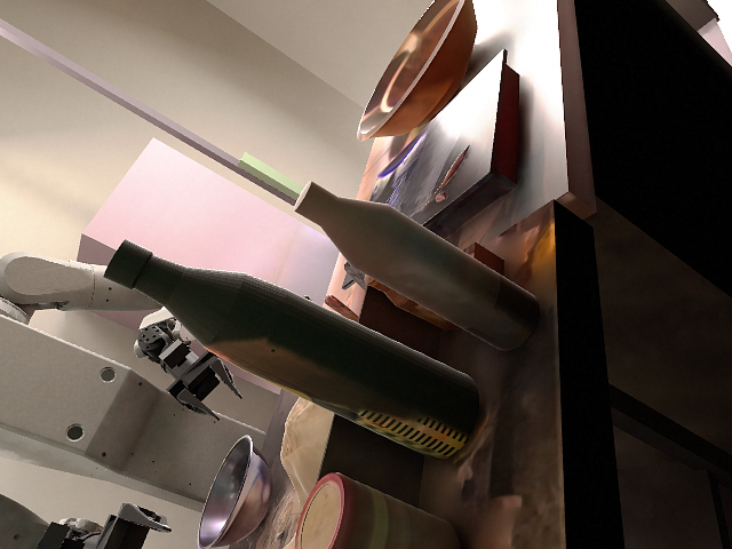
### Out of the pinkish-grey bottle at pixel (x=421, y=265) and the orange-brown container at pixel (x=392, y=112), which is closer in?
The pinkish-grey bottle, it seems.

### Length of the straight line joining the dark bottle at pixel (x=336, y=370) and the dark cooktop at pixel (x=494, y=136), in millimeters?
About 410 mm, straight-line.

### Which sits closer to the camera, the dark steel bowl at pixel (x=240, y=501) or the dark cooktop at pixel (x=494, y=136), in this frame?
The dark cooktop is in front.

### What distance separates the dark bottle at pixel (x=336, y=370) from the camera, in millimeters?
Somewhere near 395 mm.

